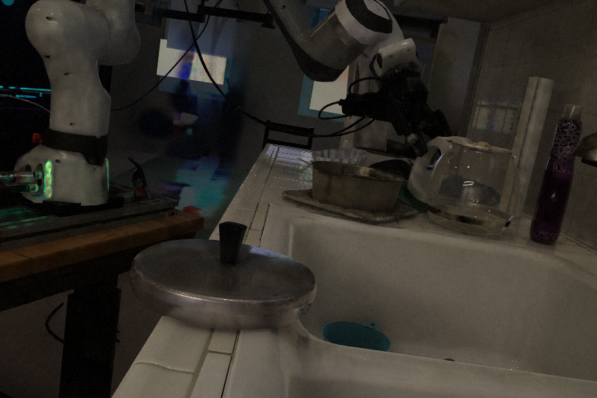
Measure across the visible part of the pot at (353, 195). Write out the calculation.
Real span: about 14.2 cm
Edges: (312, 181), (397, 194)
Apparent span = sqrt((397 - 312)^2 + (194 - 181)^2) = 86 px
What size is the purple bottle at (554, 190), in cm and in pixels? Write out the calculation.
Real span: about 23.2 cm
Edges: (541, 243), (577, 105)
Apparent span = sqrt((577 - 541)^2 + (243 - 105)^2) = 143 px
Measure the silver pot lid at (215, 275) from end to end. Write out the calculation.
Real span: about 15.2 cm
Edges: (129, 275), (314, 275)
Apparent span = 314 - 129 = 185 px
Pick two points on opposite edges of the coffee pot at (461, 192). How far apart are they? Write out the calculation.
Real span: about 14.3 cm
Edges: (453, 230), (475, 143)
Apparent span = sqrt((475 - 453)^2 + (230 - 143)^2) = 90 px
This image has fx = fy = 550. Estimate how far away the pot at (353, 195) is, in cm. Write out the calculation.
Depth = focal length * real span / apparent span = 550 * 14.2 / 86 = 90.8 cm
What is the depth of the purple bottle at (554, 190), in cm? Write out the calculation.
Depth = focal length * real span / apparent span = 550 * 23.2 / 143 = 89.2 cm
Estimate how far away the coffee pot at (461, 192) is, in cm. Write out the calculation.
Depth = focal length * real span / apparent span = 550 * 14.3 / 90 = 87.4 cm
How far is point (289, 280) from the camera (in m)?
0.455
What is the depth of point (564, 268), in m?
0.824
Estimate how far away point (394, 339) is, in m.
0.868
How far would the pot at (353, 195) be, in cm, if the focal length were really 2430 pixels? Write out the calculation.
Depth = focal length * real span / apparent span = 2430 * 14.2 / 86 = 401.2 cm
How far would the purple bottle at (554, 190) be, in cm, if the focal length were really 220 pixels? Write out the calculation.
Depth = focal length * real span / apparent span = 220 * 23.2 / 143 = 35.7 cm
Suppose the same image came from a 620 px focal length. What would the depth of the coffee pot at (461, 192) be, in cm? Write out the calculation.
Depth = focal length * real span / apparent span = 620 * 14.3 / 90 = 98.5 cm
